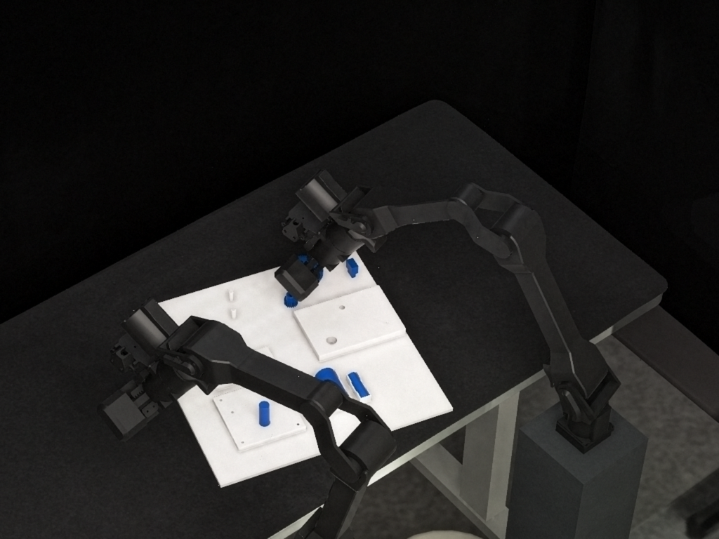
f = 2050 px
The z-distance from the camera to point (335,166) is 3.53 m.
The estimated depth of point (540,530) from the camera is 3.24 m.
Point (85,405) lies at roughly 3.15 m from the camera.
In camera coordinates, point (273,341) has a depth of 3.24 m.
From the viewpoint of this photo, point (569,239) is 3.42 m away.
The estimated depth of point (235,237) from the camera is 3.41 m.
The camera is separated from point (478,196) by 2.96 m.
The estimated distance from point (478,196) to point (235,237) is 0.59 m.
